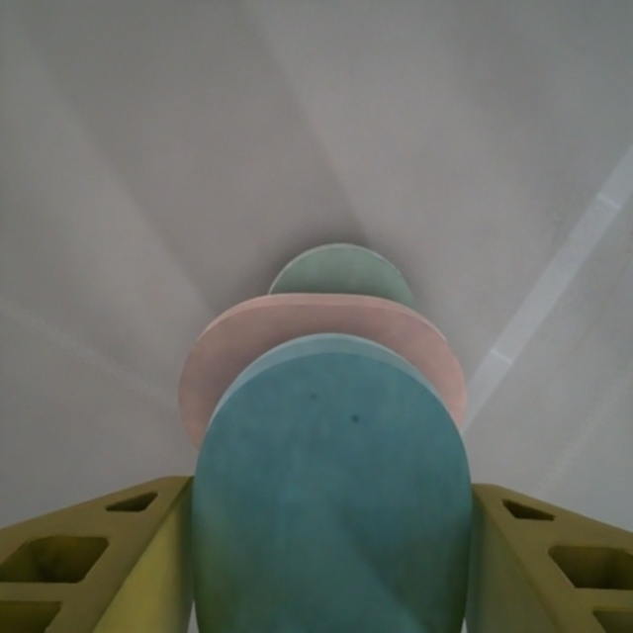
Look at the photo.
Estimate the distance between the camera and the spot at <159, 408>. In inches, please.
Depth: 6.8 inches.
I want to know how far the spot at <569, 126> is from the camera. In inches, please.
Roughly 6.1 inches.
What is the depth value of the spot at <118, 424> in inches?
I'd estimate 6.8 inches.
Can you estimate how far the spot at <329, 189> is from the spot at <610, 214> in inches?
Looks like 3.2 inches.
Checking: how far is the spot at <180, 526> from my camera right now in inches?
About 3.2 inches.
Which sits in front relative to the camera, the spot at <483, 591> or the spot at <329, 189>?
Going with the spot at <483, 591>.
Give me the direct distance from the spot at <180, 526> to the spot at <569, 126>. In inches, please.
roughly 5.6 inches
